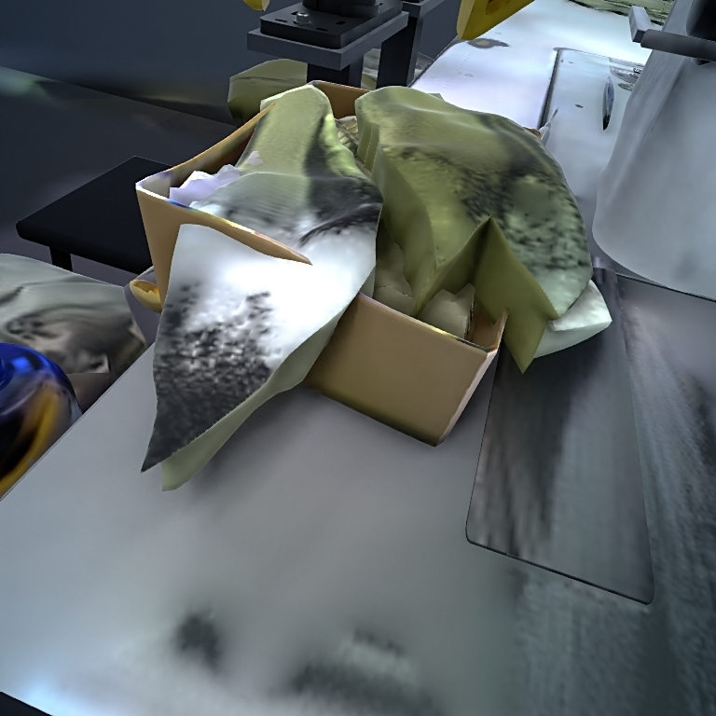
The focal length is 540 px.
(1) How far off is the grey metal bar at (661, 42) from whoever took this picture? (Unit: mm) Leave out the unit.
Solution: 191
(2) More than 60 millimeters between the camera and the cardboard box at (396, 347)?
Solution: Yes
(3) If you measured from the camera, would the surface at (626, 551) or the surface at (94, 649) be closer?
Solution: surface at (94, 649)
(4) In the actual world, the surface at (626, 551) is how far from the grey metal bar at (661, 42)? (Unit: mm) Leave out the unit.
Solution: 174
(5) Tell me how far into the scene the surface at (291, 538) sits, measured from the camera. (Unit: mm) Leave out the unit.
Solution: 137
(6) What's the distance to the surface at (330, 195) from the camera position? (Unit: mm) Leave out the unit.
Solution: 183
